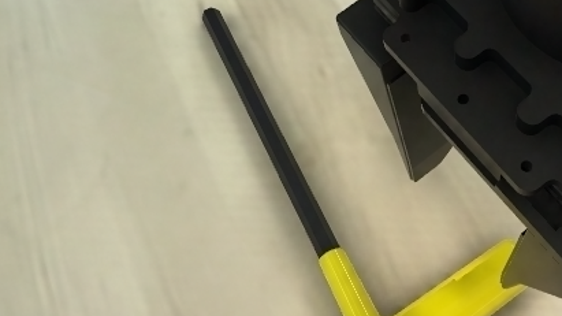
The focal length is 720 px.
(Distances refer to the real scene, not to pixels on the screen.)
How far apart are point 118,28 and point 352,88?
0.120 metres

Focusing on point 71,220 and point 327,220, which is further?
point 71,220

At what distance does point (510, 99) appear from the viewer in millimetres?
147

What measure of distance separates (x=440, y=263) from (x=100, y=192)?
0.147 metres

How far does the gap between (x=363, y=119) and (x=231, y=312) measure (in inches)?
3.77

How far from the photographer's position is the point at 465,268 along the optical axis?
25.8cm

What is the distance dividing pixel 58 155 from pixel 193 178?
64 millimetres

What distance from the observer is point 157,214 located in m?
0.308

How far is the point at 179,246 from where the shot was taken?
300 mm

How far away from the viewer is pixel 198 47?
0.341 metres

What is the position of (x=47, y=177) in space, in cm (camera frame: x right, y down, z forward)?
(-10.0, 0.8, 32.7)

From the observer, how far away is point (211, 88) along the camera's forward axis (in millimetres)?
330

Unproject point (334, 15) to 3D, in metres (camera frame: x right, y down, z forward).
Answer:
(0.025, -0.067, 0.334)

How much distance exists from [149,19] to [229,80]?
0.056 m

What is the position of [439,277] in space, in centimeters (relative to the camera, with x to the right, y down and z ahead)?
(6.1, 4.6, 27.2)

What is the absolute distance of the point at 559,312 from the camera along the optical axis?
0.257 meters

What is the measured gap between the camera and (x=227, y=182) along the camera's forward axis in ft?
1.010

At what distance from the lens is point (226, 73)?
1.089 feet

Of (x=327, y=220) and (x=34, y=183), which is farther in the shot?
(x=34, y=183)

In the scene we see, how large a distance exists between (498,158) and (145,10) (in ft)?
0.822
